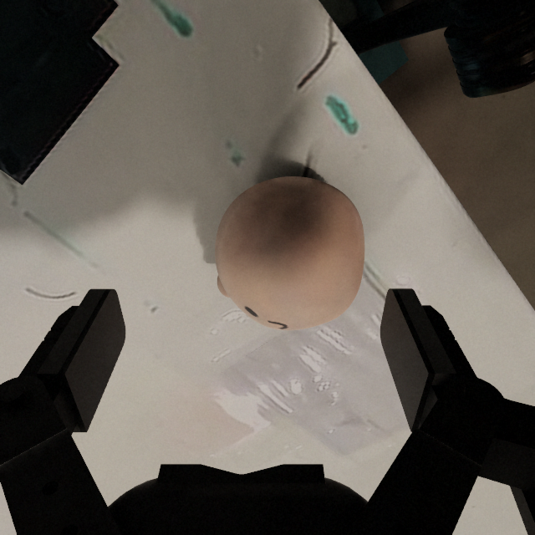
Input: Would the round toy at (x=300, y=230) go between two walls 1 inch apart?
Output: nope
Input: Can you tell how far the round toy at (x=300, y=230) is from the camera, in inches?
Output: approx. 8.1 inches
